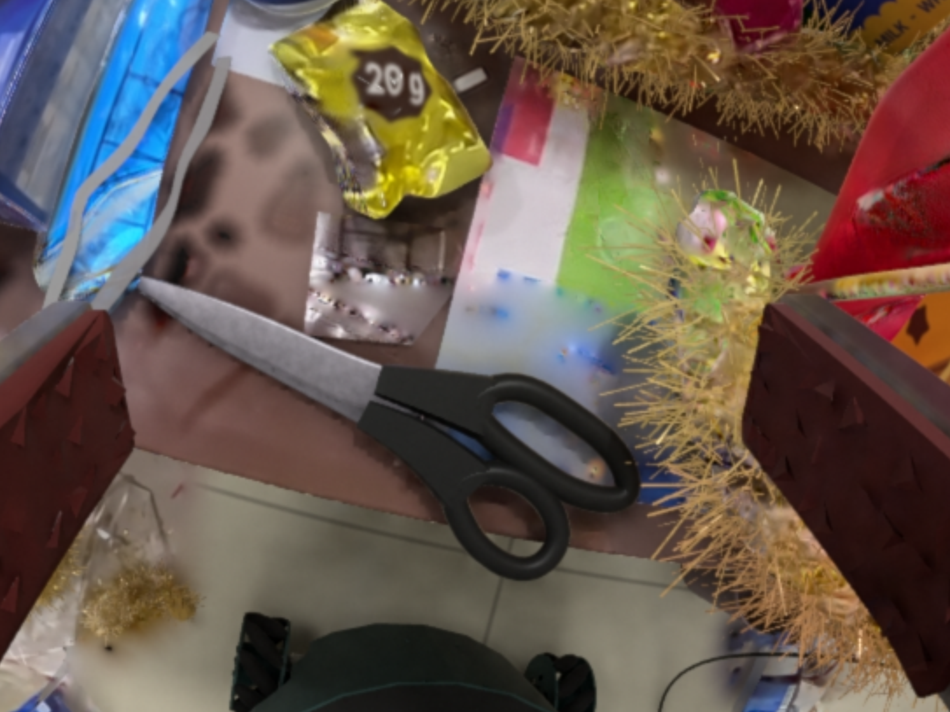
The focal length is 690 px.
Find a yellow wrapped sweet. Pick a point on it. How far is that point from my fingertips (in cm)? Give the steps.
Where the fingertips would meet: pixel (437, 380), depth ≈ 7.0 cm
Yellow wrapped sweet: pixel (371, 104), depth ≈ 21.1 cm
Forward = object depth - fingertip depth = 21.1 - 7.0 = 14.1 cm
Right of the fingertips ≈ -2.6 cm
Down from the fingertips ≈ -7.4 cm
Distance = √(forward² + right² + down²) = √(14.1² + (-2.6)² + (-7.4)²) = 16.1 cm
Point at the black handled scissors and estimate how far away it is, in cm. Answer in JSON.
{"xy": [396, 406], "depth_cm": 22.0}
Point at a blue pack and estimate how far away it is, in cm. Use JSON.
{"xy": [133, 69], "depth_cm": 21.0}
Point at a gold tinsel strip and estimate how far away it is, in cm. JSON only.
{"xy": [714, 345], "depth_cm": 18.1}
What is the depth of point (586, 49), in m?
0.209
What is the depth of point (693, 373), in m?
0.184
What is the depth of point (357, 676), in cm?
68.0
